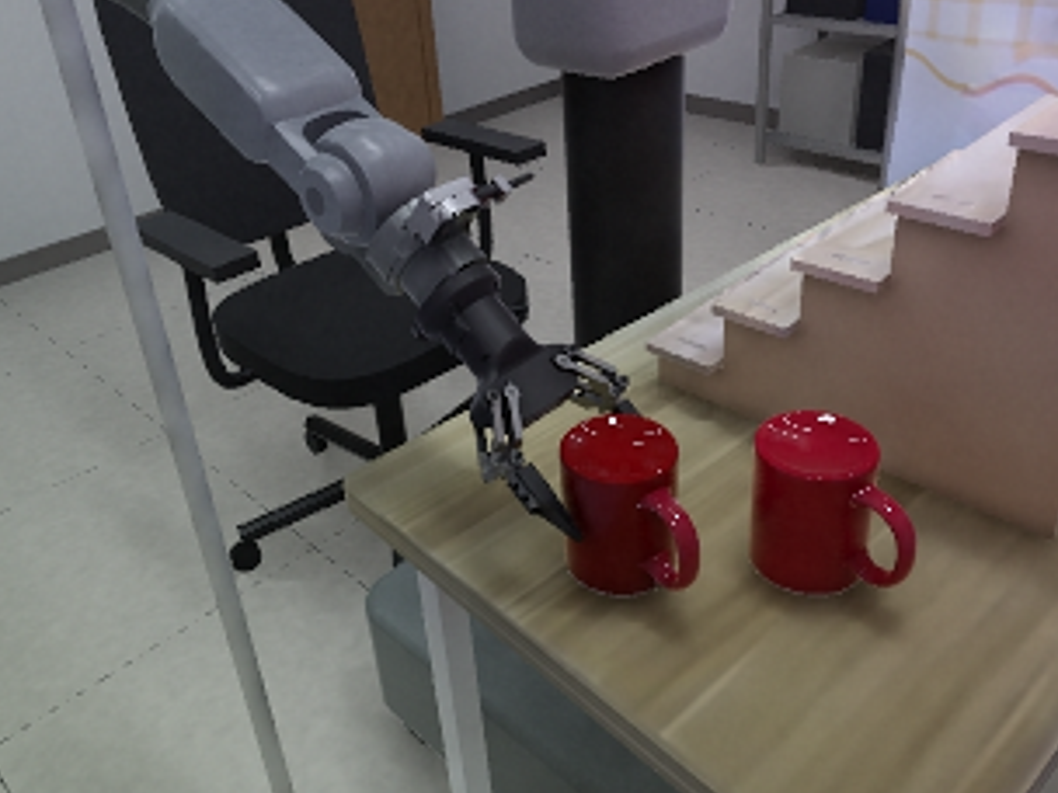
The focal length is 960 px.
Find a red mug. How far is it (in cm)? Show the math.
Location: (638, 533)
Endpoints: (623, 414), (634, 594)
Span in pixels = √((634 - 623)² + (594 - 414)²) = 180 px
True span ≈ 11.9 cm
Distance = focal length × true span / span in pixels = 960 × 11.9 / 180 = 63.5 cm
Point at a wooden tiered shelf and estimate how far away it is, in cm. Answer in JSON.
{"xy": [1004, 231], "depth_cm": 60.4}
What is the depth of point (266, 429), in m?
2.189
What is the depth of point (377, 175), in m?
0.683
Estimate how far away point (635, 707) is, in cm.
56.3
